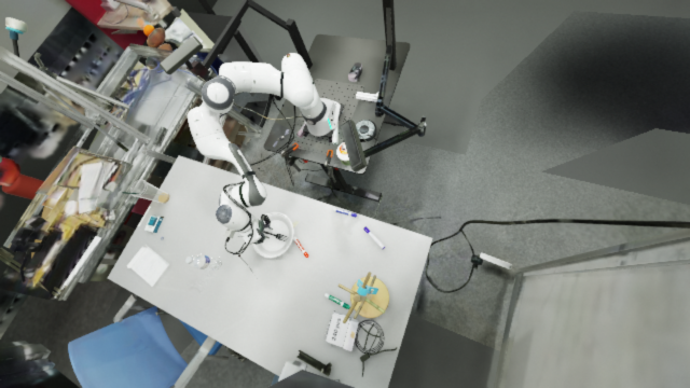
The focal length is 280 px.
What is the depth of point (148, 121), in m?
1.837
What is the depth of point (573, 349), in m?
0.976
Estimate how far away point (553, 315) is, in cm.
116.6
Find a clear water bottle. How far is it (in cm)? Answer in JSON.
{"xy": [202, 260], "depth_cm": 123.4}
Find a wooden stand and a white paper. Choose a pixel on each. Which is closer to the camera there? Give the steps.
Wooden stand: at (374, 309), depth ≈ 114.2 cm
White paper: at (149, 262), depth ≈ 145.6 cm
Compare the depths: 114.2 < 145.6
Closer: wooden stand
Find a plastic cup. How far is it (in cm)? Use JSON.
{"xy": [161, 195], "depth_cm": 151.7}
